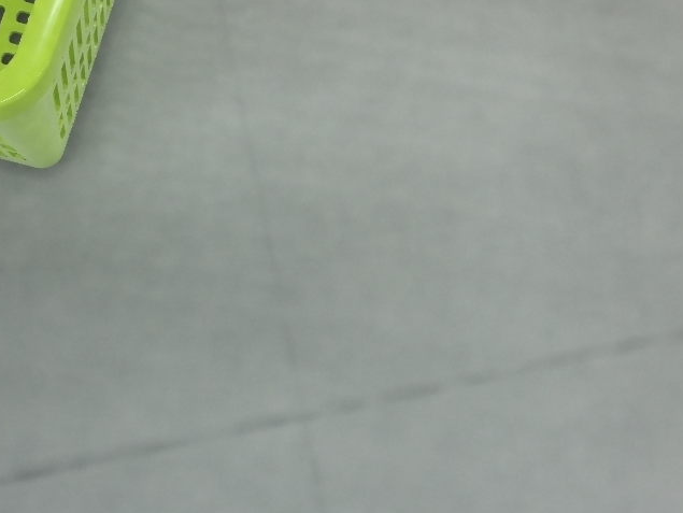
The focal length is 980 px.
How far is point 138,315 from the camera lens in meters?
0.545

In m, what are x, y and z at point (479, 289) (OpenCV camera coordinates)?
(0.080, 0.019, 0.568)

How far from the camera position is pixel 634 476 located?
55.0 centimetres

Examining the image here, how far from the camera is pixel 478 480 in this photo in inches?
21.31

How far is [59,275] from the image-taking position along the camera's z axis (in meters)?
0.546

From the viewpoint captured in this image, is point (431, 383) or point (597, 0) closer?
point (431, 383)

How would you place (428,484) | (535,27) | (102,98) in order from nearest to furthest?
(428,484), (102,98), (535,27)

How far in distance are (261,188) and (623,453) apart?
256 millimetres

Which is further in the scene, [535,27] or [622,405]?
[535,27]

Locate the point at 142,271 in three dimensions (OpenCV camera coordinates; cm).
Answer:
(-11.2, 0.8, 55.1)

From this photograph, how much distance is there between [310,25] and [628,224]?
22.8 centimetres

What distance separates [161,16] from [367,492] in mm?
305

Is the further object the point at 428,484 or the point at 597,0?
the point at 597,0

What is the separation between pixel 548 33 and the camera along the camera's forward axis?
0.615 m

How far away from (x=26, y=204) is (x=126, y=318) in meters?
0.087

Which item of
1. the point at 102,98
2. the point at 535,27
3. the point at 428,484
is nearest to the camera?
the point at 428,484

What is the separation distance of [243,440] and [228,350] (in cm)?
5.0

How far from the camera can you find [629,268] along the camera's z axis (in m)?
0.581

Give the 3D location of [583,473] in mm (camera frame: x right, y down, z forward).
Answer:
(136, 122, 548)

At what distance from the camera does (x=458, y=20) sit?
61.0cm

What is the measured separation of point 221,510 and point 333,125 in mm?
230

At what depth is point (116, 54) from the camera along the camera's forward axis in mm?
582

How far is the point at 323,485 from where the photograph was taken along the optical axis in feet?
1.746
